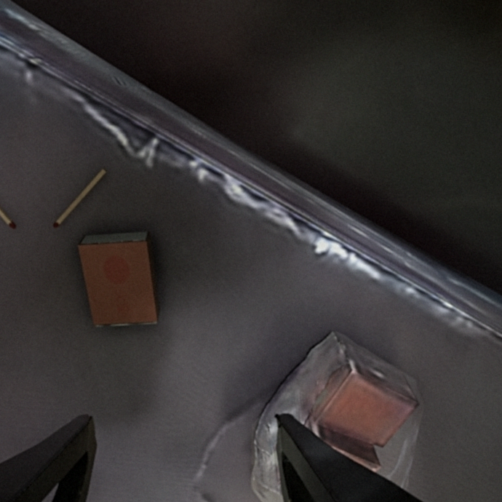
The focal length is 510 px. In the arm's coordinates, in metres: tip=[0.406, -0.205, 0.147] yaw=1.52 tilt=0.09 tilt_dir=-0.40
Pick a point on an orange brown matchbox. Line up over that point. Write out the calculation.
Orange brown matchbox: at (126, 268)
Spot straight below the gripper: (198, 278)
Offset right in the picture ≈ -0.038 m
Offset up in the picture ≈ 0.012 m
Picture right, in the arm's axes = (cos(yaw), sin(yaw)) = (cos(1.52), sin(1.52)) = (0.051, 0.999)
Picture up, in the arm's axes = (-sin(yaw), cos(yaw)) = (-0.999, 0.051)
Move = offset right × picture right + offset up × picture up = -0.038 × (0.051, 0.999) + 0.012 × (-0.999, 0.051) = (-0.014, -0.037) m
Goal = tip + move = (0.406, -0.205) + (-0.014, -0.037) = (0.392, -0.242) m
Length of the move = √((-0.014)² + (-0.037)²) = 0.040 m
Lined up before the move (within 0.02 m)? 0.040 ≥ 0.02, so no
